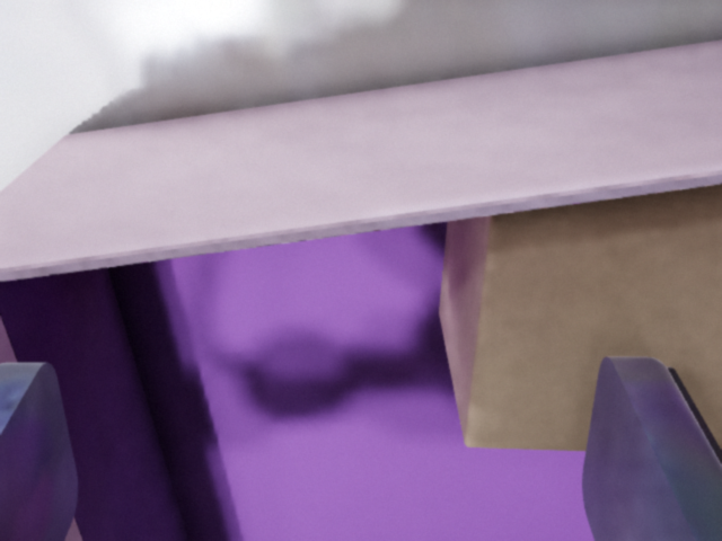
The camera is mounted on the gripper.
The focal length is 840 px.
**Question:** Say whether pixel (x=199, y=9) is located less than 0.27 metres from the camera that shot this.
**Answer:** Yes

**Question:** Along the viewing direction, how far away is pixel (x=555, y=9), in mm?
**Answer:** 160 millimetres

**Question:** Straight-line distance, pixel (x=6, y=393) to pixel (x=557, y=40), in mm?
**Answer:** 121 millimetres

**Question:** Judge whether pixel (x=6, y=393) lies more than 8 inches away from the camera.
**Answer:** No

